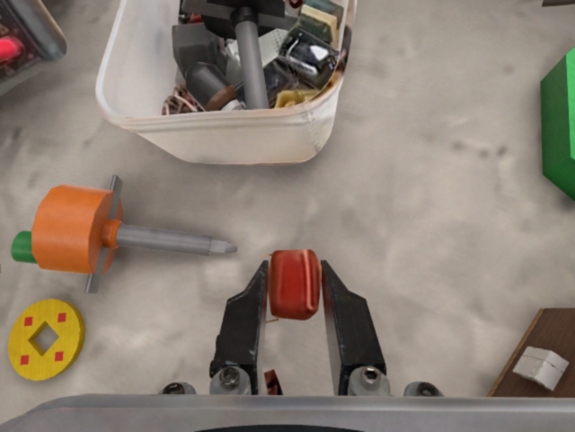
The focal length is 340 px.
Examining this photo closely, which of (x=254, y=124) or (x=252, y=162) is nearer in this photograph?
(x=254, y=124)

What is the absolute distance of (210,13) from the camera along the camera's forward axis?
0.182m

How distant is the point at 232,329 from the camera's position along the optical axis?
102mm

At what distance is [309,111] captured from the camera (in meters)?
0.140

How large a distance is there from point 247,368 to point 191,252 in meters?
0.111

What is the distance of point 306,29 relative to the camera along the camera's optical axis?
20.2 centimetres

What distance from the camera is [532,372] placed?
135 mm

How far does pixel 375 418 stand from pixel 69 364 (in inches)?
9.01

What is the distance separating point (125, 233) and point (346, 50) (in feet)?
0.473

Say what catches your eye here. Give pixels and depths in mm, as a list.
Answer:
- orange cylinder (90, 245): 169 mm
- red capacitor (293, 276): 142 mm
- yellow disc (50, 366): 191 mm
- dark grey cylinder (203, 87): 178 mm

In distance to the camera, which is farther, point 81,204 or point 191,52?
point 191,52

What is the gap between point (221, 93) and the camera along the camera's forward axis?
0.179 metres

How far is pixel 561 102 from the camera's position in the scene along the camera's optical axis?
181mm

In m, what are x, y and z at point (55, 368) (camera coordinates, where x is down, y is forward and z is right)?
(0.085, 0.190, -0.130)

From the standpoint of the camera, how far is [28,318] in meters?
0.200

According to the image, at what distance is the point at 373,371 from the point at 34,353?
202 millimetres

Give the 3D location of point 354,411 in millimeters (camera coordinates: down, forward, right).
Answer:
(9, 16, 3)

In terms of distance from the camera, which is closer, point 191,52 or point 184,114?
point 184,114
